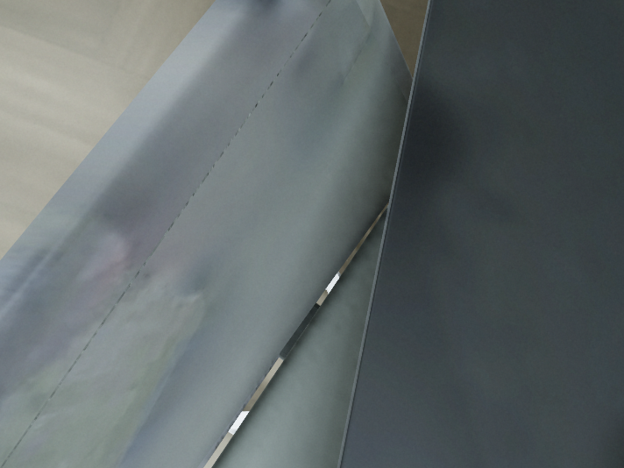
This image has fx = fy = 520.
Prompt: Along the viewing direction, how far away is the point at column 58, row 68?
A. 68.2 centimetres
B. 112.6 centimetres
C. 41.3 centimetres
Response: B

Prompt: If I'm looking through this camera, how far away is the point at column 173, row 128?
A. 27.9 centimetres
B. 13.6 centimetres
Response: A

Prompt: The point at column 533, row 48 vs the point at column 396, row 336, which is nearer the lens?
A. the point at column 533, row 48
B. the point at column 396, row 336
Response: B

